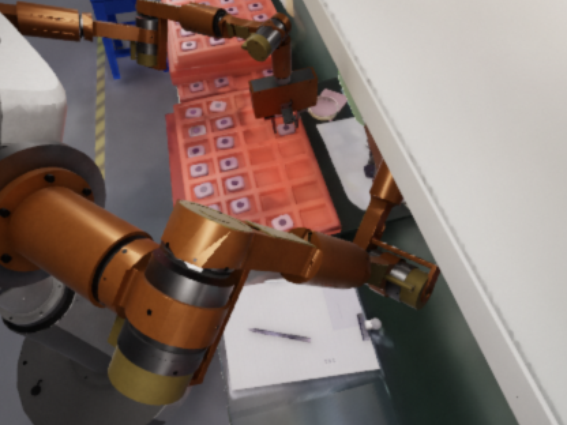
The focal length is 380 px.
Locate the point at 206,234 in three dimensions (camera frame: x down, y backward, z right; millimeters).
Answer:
(18, -300, -62)

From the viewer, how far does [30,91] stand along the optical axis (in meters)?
0.394

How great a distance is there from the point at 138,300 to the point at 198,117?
2.675 ft

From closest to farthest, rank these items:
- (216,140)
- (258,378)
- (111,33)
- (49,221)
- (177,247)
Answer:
(177,247) < (49,221) < (258,378) < (111,33) < (216,140)

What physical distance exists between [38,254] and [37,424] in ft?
3.322

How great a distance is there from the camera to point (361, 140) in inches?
40.08

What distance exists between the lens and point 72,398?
42.64 inches

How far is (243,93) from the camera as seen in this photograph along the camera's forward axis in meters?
1.085

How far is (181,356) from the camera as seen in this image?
12.25 inches

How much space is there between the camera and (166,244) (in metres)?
0.309

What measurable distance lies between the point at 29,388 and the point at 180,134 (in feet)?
2.881

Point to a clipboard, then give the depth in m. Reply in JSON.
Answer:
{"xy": [261, 363], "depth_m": 0.763}

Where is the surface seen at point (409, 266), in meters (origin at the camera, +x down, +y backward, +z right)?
(0.086, -0.615, 0.200)

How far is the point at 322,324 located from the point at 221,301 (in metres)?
0.526

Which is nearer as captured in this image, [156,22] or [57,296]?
[57,296]

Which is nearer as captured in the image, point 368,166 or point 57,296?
point 57,296

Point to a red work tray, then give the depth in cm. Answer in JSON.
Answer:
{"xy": [278, 175], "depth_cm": 94.4}

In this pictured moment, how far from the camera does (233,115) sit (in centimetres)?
104.1

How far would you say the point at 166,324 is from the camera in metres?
0.298
